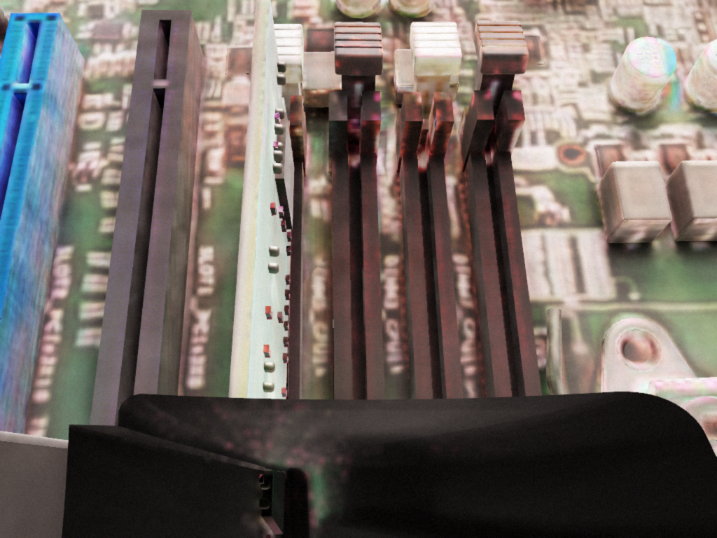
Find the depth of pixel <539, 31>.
Approximately 125 millimeters.
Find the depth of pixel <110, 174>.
Approximately 112 millimeters.
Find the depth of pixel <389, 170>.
Approximately 113 millimeters.
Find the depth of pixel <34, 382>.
Approximately 98 millimeters.
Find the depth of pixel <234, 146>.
Approximately 114 millimeters.
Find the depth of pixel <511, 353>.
Approximately 98 millimeters.
